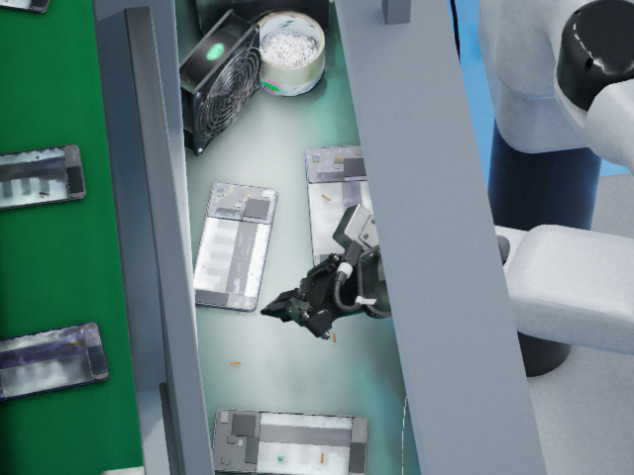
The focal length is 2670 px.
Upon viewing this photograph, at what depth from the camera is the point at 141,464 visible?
2.80 metres

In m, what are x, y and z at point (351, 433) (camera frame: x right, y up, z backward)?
(0.036, -0.207, -2.812)

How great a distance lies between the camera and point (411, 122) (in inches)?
77.63

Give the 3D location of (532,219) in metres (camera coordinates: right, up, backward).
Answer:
(0.253, 0.021, -3.132)

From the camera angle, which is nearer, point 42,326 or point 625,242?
point 625,242

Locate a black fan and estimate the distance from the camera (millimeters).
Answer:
(209, 71), 2928 millimeters

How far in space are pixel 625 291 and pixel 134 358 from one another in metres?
0.48

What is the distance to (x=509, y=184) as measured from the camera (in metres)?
3.10

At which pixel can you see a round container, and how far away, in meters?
(285, 54), 3.037 meters

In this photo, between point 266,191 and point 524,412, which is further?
point 266,191

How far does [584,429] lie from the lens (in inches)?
133.64

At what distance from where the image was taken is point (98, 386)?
112.33 inches

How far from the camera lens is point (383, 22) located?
2023 mm

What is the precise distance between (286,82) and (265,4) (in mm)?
94

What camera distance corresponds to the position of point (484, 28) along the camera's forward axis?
2.96 metres

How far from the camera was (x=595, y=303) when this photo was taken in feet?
8.23

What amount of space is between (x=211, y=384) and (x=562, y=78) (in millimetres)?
520

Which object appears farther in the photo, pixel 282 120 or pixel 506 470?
pixel 282 120

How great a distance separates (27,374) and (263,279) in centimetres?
27.8
